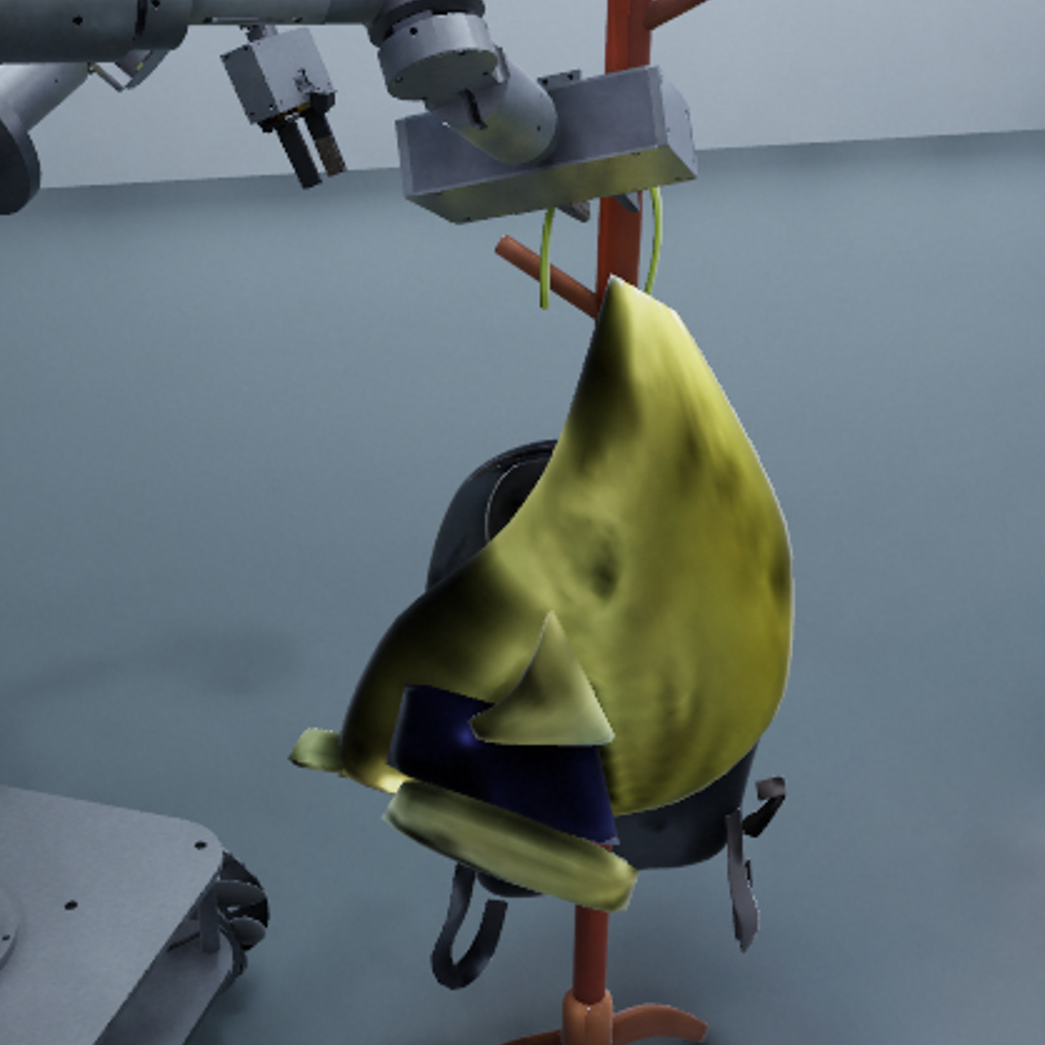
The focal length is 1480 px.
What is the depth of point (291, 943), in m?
1.811
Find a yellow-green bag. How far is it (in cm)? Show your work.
Position in the image: (546, 681)
Opposite edges: (522, 506), (789, 677)
Size in the image = √((789 - 522)² + (677 - 506)²) = 317 px
True size ≈ 23.4 cm
Depth = focal length · true size / size in the image = 1480 · 23.4 / 317 = 109.2 cm
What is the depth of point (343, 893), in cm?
189.4
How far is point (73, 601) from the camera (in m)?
2.535
